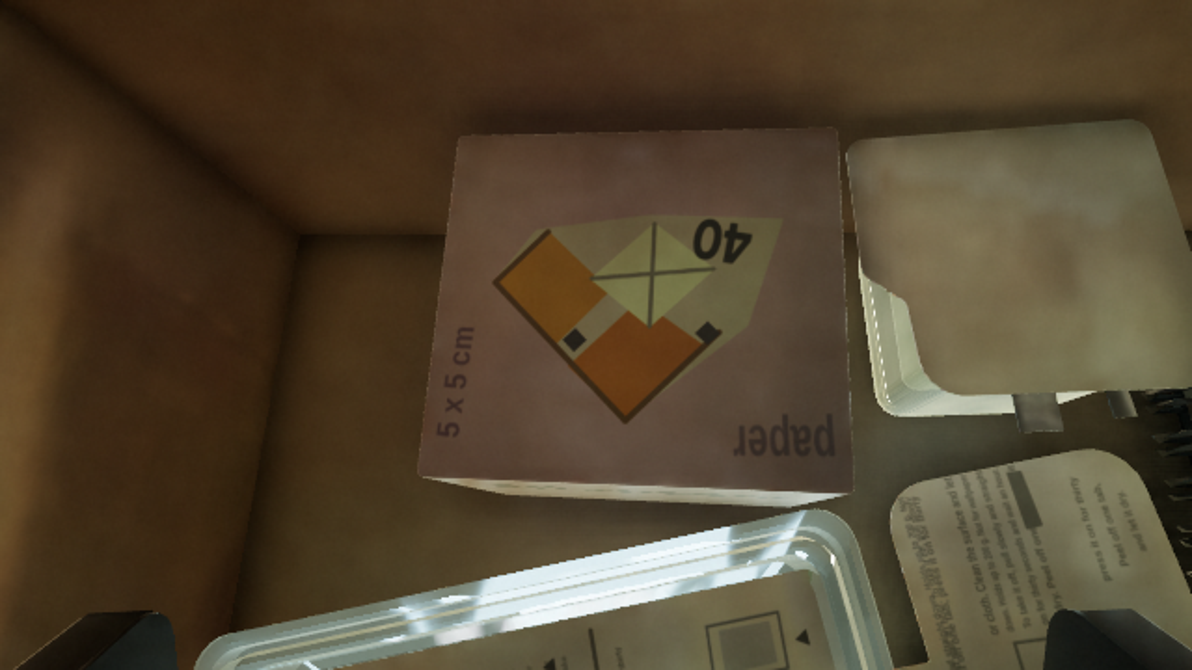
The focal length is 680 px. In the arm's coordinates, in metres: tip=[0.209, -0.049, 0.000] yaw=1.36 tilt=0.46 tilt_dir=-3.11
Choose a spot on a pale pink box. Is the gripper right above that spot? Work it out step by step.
Pale pink box: at (548, 306)
Where the gripper would land: (634, 592)
Gap right in the image ≈ -0.010 m
Gap up in the image ≈ 0.043 m
Image right, in the arm's axes = (cos(yaw), sin(yaw)) = (cos(1.36), sin(1.36)) = (0.209, 0.978)
Image up, in the arm's axes = (-sin(yaw), cos(yaw)) = (-0.978, 0.209)
Move = gap right × image right + gap up × image up = -0.010 × (0.209, 0.978) + 0.043 × (-0.978, 0.209) = (-0.044, -0.001) m
Target = tip + move = (0.209, -0.049) + (-0.044, -0.001) = (0.165, -0.050) m
Length of the move = √((-0.044)² + (-0.001)²) = 0.044 m
Lined up (within 0.02 m)? 0.044 ≥ 0.02, so no
